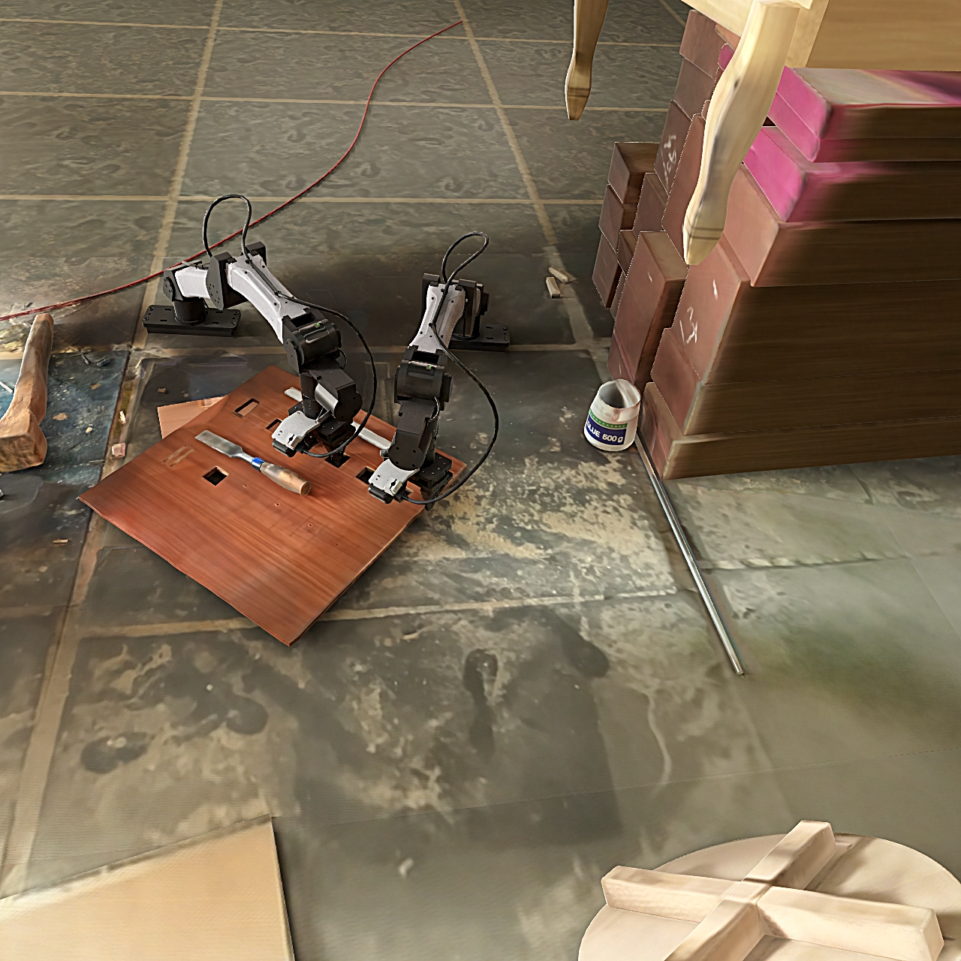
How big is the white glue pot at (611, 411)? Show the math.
Physical span: about 14.4 cm
Edges: (604, 450), (624, 380)
Span in the image = sqrt((624 - 604)^2 + (450 - 380)^2) = 73 px
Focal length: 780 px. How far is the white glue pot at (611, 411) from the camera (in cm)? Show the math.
Depth = focal length * physical span / span in the image = 780 * 14.4 / 73 = 153.9 cm
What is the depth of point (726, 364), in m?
1.333
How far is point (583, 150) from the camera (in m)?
2.513
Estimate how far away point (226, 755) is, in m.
1.084
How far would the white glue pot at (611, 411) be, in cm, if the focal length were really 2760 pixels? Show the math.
Depth = focal length * physical span / span in the image = 2760 * 14.4 / 73 = 544.4 cm
